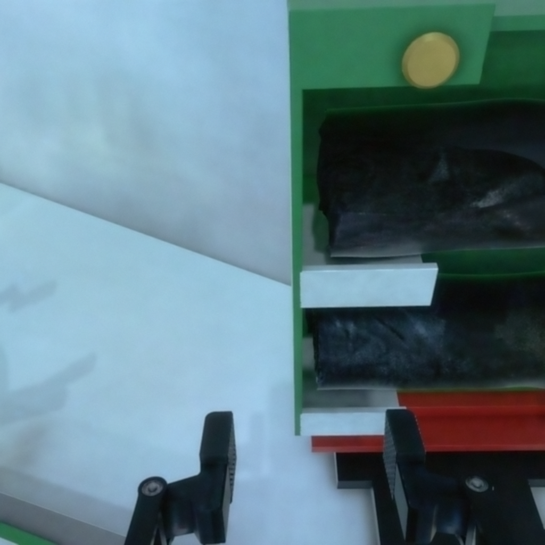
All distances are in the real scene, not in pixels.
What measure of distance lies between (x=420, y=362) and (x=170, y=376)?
23.2 centimetres

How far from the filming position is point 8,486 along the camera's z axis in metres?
0.351

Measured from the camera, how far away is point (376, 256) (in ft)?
0.618

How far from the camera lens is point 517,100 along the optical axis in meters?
0.176

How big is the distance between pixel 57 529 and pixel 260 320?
214 mm

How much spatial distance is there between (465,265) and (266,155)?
0.610 ft

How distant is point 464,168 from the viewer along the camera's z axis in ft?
0.536

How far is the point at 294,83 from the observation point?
0.134 m

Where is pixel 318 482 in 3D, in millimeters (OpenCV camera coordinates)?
(27, 127, 346)

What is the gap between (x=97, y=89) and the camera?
0.452 m

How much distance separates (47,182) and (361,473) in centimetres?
41.8

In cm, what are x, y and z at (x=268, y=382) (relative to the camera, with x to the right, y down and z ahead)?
(-0.3, 7.7, 40.1)

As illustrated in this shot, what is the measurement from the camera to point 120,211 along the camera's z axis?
1.767ft

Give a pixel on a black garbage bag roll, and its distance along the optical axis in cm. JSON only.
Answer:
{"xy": [446, 162], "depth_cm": 16.3}

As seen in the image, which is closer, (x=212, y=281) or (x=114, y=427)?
(x=114, y=427)

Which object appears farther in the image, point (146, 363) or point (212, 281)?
point (212, 281)

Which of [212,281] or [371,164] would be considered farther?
[212,281]

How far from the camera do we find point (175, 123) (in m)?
0.433
